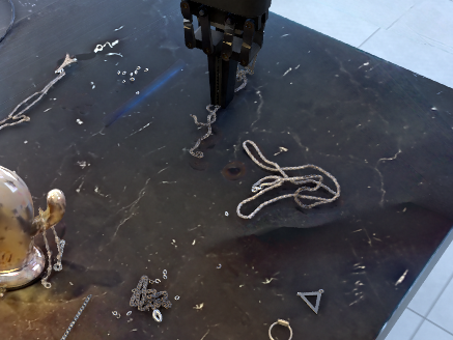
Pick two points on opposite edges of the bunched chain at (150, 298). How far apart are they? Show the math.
Real size ≈ 3.0 cm
Edge pixels: (135, 289), (167, 308)
Apparent size = √((167 − 135)² + (308 − 289)²) = 37 px
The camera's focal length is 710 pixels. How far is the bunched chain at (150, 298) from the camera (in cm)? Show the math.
Distance = focal length × real size ÷ apparent size = 710 × 3.0 ÷ 37 = 57.6 cm
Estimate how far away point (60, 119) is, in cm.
72.4
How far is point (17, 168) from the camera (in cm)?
67.1
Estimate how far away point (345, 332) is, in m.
0.544
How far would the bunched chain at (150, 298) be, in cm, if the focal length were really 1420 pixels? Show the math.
Distance = focal length × real size ÷ apparent size = 1420 × 3.0 ÷ 37 = 115.1 cm
